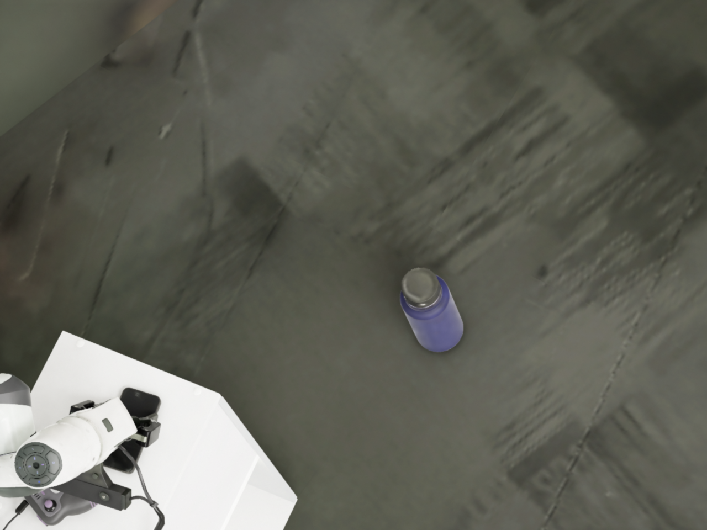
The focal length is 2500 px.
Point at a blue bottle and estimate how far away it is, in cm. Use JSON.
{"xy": [439, 328], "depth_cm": 451.4}
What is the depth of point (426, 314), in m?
4.456
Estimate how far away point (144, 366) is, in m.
4.056
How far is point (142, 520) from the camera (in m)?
3.959
